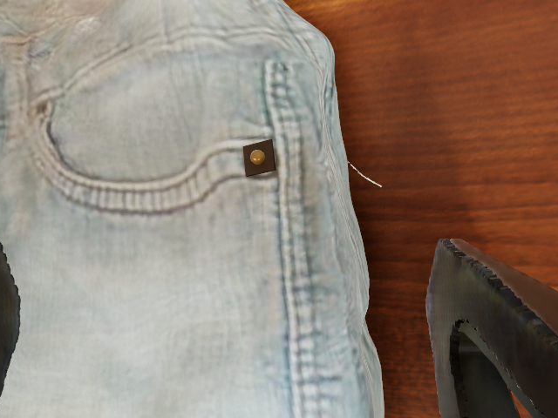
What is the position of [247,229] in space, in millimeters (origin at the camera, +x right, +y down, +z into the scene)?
(-8, 5, 139)

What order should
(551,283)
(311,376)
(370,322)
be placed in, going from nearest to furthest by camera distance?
1. (311,376)
2. (551,283)
3. (370,322)

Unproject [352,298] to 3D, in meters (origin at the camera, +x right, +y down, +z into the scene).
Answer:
(0.019, 0.023, 0.135)

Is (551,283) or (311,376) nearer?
(311,376)

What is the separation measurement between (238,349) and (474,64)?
4.36 inches

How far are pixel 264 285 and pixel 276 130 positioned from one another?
41mm

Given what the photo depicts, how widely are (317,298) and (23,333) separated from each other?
0.112m

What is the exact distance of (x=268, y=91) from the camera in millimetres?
141

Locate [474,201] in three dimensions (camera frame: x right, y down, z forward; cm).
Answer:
(5.9, -0.2, 15.8)

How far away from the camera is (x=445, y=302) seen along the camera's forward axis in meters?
0.076

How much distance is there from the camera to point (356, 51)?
0.583 ft

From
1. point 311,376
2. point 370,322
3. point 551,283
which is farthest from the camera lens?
point 370,322

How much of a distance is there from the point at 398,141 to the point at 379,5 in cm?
4.7

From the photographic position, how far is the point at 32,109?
192mm

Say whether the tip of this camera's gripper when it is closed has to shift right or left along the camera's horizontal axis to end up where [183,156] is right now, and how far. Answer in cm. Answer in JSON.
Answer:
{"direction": "left", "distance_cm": 1.9}

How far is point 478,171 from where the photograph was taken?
0.158 m

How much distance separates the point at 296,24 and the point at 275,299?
86mm

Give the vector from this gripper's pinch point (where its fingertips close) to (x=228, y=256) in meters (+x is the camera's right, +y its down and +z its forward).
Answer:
(-0.005, 0.003, 0.058)

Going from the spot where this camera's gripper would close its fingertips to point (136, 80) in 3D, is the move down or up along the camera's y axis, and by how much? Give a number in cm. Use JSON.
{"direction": "up", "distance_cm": 5.2}

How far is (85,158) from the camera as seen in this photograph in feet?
0.588

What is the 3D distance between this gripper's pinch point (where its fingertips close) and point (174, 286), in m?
0.072

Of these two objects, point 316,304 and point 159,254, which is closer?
point 316,304

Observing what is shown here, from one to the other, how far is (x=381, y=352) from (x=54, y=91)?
0.474 feet

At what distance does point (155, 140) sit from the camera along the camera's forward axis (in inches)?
6.36

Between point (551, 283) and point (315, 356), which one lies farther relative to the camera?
point (551, 283)

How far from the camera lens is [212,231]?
14.6cm

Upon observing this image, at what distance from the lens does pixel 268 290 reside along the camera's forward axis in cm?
13.4
